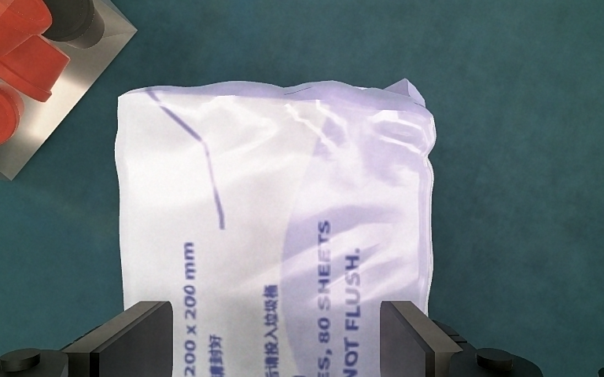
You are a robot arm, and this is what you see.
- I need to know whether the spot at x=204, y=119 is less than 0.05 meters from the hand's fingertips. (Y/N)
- N
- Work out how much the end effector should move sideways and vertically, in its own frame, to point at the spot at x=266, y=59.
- left 0.014 meters / up 0.112 meters
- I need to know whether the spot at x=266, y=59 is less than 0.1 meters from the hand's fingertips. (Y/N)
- N
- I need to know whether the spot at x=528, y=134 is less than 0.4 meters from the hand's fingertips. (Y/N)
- Y
